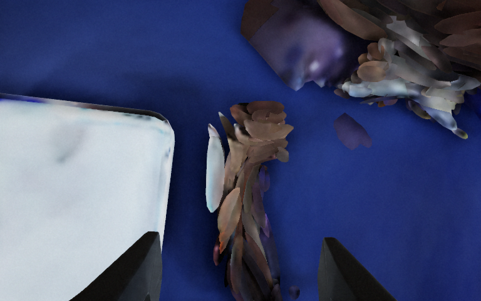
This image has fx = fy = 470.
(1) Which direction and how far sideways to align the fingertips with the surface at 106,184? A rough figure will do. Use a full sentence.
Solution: Taken left-right from the claw, the surface at 106,184 is located 0.05 meters to the left.
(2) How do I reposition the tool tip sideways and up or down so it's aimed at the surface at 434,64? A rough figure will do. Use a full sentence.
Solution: Before approaching the surface at 434,64, the arm must first move 0.07 meters to the right and 0.02 meters up.
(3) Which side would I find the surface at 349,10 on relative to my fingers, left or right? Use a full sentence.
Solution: The lateral correction needed for the surface at 349,10 is to the right.
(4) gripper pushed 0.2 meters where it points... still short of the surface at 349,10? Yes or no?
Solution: no
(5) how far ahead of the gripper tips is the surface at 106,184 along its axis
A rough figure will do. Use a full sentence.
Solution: In the pointing direction, the distance still to close between the jaws and the surface at 106,184 is 0.04 meters.
